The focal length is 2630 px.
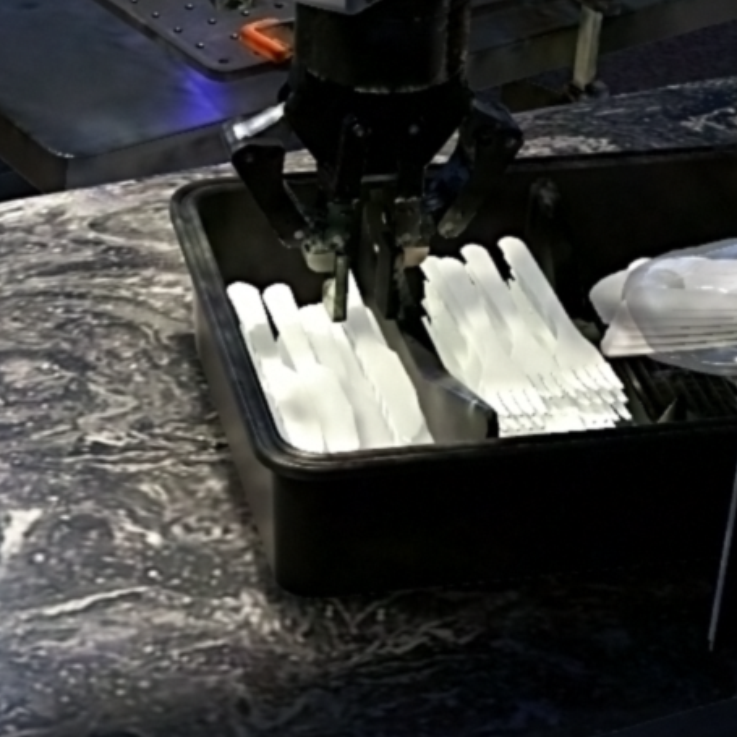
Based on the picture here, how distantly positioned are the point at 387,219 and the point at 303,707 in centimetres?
24.7

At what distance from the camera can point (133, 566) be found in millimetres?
1114

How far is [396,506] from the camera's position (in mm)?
1077

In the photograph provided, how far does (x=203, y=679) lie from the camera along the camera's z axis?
41.54 inches

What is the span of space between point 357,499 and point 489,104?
207 millimetres

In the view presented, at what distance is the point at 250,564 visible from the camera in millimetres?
1120

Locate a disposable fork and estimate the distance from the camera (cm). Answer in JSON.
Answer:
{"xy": [570, 358], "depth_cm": 117.2}

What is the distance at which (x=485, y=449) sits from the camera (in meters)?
1.06

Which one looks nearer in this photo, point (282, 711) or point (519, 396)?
point (282, 711)

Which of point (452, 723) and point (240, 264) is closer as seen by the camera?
point (452, 723)

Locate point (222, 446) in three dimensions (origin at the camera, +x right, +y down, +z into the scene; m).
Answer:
(-0.066, 0.035, 1.191)

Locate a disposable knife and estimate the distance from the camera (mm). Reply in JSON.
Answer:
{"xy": [334, 420], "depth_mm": 1138}

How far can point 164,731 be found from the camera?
102.8cm

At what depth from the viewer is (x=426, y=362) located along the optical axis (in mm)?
1178

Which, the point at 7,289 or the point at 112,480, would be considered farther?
the point at 7,289

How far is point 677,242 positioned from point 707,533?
0.21 metres

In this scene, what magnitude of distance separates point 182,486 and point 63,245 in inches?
8.43

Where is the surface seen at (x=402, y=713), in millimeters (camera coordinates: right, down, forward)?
(14, 137, 1045)

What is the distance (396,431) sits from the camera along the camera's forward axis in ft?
3.73
